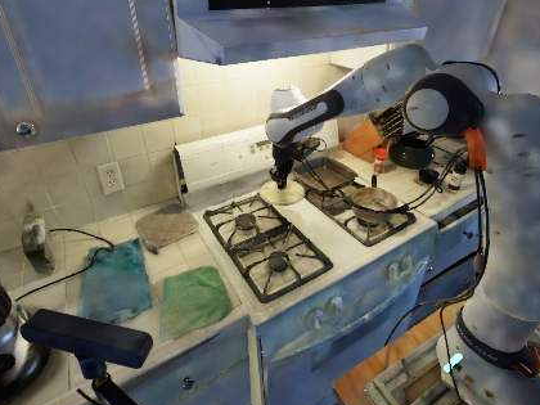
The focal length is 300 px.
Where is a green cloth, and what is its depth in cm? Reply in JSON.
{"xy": [207, 291], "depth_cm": 85.2}
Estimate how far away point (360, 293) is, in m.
0.963
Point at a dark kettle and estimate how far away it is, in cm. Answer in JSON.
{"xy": [406, 151], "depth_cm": 140.1}
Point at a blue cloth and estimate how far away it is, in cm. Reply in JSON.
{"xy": [117, 286], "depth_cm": 86.9}
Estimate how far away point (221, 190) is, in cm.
126.2
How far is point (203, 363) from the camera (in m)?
0.794
